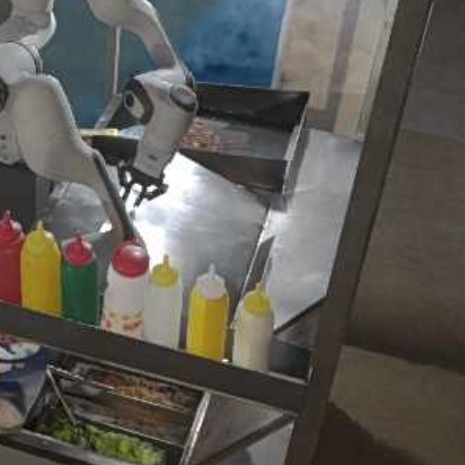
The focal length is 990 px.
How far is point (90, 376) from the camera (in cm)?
216.9
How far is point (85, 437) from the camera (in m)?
2.030
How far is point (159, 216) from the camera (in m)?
2.410
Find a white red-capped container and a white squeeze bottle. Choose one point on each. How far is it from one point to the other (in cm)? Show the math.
White red-capped container: at (131, 314), depth ~ 159.3 cm
White squeeze bottle: at (157, 299), depth ~ 155.8 cm
Offset in the image plane ~ 4.9 cm
Depth offset = 159.3 - 155.8 = 3.5 cm
Total distance = sqrt(offset in the image plane**2 + depth offset**2) = sqrt(4.9**2 + 3.5**2) = 6.0 cm
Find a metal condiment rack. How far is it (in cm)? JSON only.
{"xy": [98, 351], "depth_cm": 165.7}
